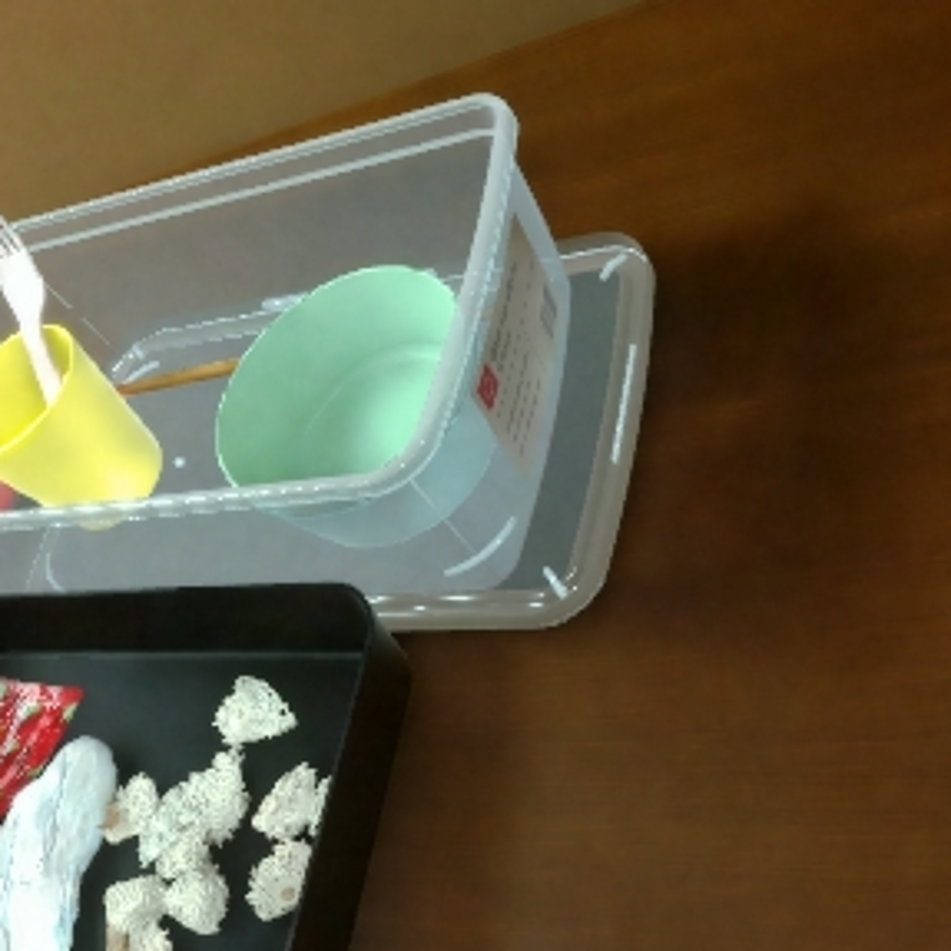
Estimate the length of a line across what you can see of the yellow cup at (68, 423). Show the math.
Real size ≈ 6.7 cm
Opposite edges: (0, 480), (112, 388)
Size in pixels = √((112 - 0)² + (480 - 388)²) = 145 px
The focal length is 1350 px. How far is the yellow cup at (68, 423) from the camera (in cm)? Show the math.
Depth = focal length × real size / size in pixels = 1350 × 6.7 / 145 = 62.4 cm
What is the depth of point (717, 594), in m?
0.48
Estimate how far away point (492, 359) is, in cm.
49.1
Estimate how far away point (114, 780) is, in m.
0.56
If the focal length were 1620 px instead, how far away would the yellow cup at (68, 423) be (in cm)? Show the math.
Depth = focal length × real size / size in pixels = 1620 × 6.7 / 145 = 74.9 cm
